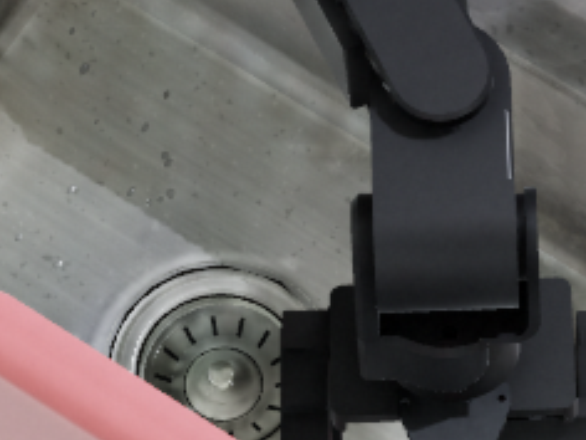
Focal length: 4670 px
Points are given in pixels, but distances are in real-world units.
[request] distance between point (x=559, y=160) and point (x=202, y=222)?
[reply] 0.21 metres.
[request] If I drew a straight line from point (x=408, y=58) to point (x=187, y=252), how long would it be?
[reply] 0.49 metres.
[request] Which has more distance from the camera: point (x=408, y=58) or point (x=333, y=274)?
[reply] Point (x=333, y=274).
[request] Please report the distance between the lens and point (x=202, y=222).
[reply] 2.35 metres.
[request] How far from the camera would you say point (x=559, y=160) is?
[reply] 2.24 metres.
[request] What's the depth to point (x=167, y=294)?
[reply] 2.34 metres.
[request] How far is point (x=187, y=252) from where the picture was taken?
[reply] 2.34 metres.
